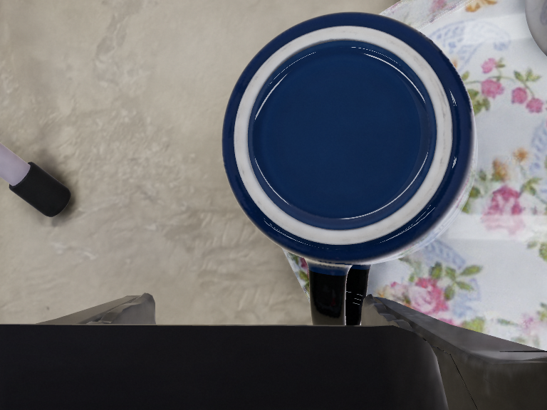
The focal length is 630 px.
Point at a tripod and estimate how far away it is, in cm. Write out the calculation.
Position in the image: (20, 180)
Edge pixels: (17, 195), (39, 166)
Span in pixels = √((39 − 17)² + (195 − 166)²) = 36 px
Real span ≈ 1.7 cm
Depth = focal length × real span ÷ span in pixels = 630 × 1.7 ÷ 36 = 29.8 cm
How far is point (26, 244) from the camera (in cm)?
33.3
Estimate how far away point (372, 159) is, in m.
0.198
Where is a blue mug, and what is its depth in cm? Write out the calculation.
Position in the image: (319, 124)
Edge pixels: (282, 31), (417, 250)
Span in pixels = √((417 − 282)² + (250 − 31)²) = 257 px
Real span ≈ 8.3 cm
Depth = focal length × real span ÷ span in pixels = 630 × 8.3 ÷ 257 = 20.3 cm
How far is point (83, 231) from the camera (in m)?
0.324
